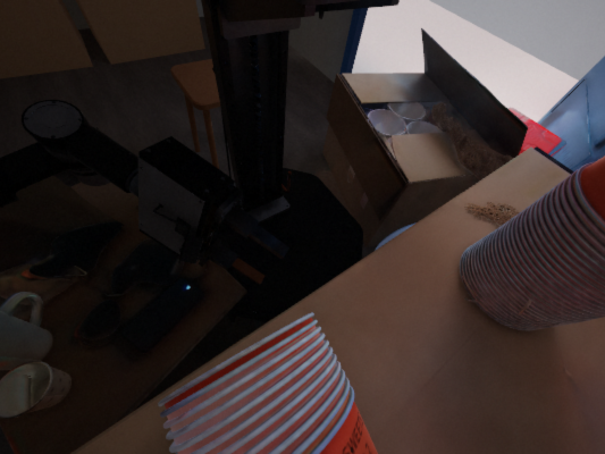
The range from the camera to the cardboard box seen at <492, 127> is 919 millimeters.
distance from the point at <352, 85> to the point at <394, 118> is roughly 239 millimeters
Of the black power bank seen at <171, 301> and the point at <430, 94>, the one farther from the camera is the point at <430, 94>.
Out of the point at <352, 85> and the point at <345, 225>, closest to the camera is the point at <345, 225>.
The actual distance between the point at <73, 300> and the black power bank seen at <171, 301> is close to 207 millimeters.
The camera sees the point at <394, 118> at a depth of 1055 millimeters.
